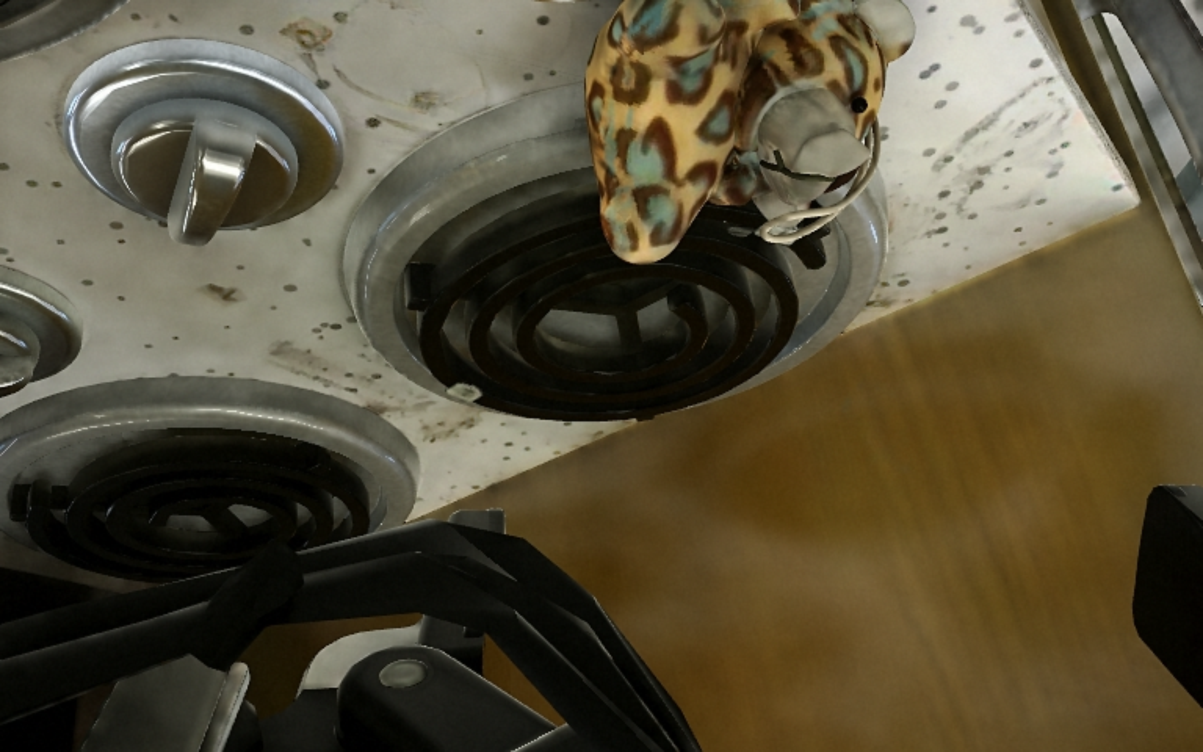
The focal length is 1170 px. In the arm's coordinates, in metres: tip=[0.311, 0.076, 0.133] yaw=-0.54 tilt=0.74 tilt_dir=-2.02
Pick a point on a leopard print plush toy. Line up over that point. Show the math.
Leopard print plush toy: at (652, 102)
Where the gripper would land: (714, 78)
Offset right in the picture ~ -0.012 m
Offset up in the picture ~ 0.000 m
Picture right, in the arm's axes = (cos(yaw), sin(yaw)) = (cos(-0.54), sin(-0.54)) = (0.858, -0.514)
Picture up, in the arm's axes = (-sin(yaw), cos(yaw)) = (0.514, 0.858)
Move = offset right * picture right + offset up * picture up = -0.012 * (0.858, -0.514) + 0.000 * (0.514, 0.858) = (-0.010, 0.006) m
Goal = tip + move = (0.311, 0.076) + (-0.010, 0.006) = (0.301, 0.082) m
Length of the move = sqrt((-0.010)**2 + 0.006**2) = 0.012 m
Lined up before moving (within 0.02 m)? 0.012 < 0.02, so yes
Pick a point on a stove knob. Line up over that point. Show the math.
Stove knob: at (256, 173)
Where the gripper would land: (714, 78)
Offset right in the picture ~ -0.089 m
Offset up in the picture ~ -0.027 m
Picture right, in the arm's axes = (cos(yaw), sin(yaw)) = (cos(-0.54), sin(-0.54)) = (0.858, -0.514)
Picture up, in the arm's axes = (-sin(yaw), cos(yaw)) = (0.514, 0.858)
Move = offset right * picture right + offset up * picture up = -0.089 * (0.858, -0.514) + (-0.027) * (0.514, 0.858) = (-0.090, 0.023) m
Goal = tip + move = (0.311, 0.076) + (-0.090, 0.023) = (0.221, 0.099) m
Length of the move = sqrt((-0.090)**2 + 0.023**2) = 0.093 m
Lined up before moving (within 0.02 m)? 0.093 >= 0.02, so no
